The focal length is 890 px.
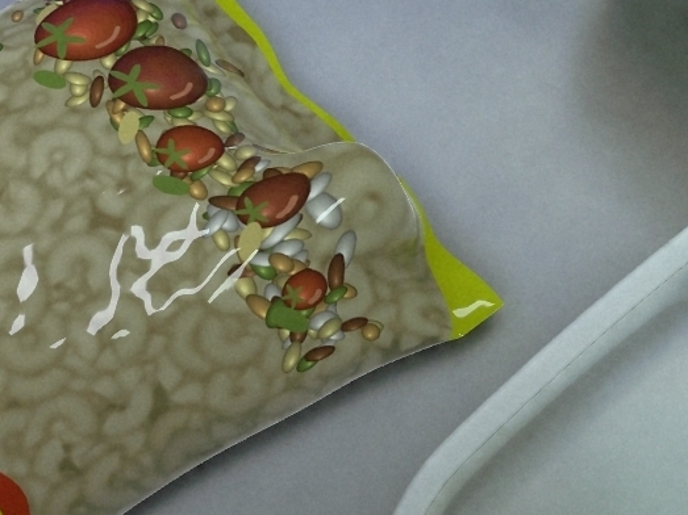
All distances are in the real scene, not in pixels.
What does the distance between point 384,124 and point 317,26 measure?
0.120 ft

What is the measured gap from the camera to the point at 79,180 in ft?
0.645

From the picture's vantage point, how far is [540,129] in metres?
0.253

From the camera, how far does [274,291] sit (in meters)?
0.196

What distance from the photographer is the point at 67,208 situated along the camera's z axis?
0.639 feet

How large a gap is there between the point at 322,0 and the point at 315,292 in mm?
106

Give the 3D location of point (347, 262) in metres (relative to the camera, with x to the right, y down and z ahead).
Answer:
(0.001, 0.001, 0.205)

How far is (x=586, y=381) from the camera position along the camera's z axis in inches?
8.65

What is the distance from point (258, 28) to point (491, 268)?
0.304 ft

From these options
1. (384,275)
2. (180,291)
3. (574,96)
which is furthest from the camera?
(574,96)

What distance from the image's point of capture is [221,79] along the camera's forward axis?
0.737ft

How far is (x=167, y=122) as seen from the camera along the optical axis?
0.205 m

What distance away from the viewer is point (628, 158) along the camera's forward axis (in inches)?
9.86

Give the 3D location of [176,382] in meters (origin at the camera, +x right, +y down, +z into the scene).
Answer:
(-0.036, 0.027, 0.192)

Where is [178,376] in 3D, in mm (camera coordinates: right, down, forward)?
(-36, 26, 192)

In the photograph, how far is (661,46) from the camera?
26.2 centimetres

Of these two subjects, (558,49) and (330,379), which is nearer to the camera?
(330,379)

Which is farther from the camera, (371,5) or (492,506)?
(371,5)

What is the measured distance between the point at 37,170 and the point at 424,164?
0.341 ft

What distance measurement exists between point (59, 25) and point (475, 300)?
0.397ft

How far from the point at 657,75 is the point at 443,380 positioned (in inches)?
4.31

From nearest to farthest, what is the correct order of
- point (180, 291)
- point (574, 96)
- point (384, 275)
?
point (180, 291) < point (384, 275) < point (574, 96)

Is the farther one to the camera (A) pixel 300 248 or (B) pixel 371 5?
(B) pixel 371 5
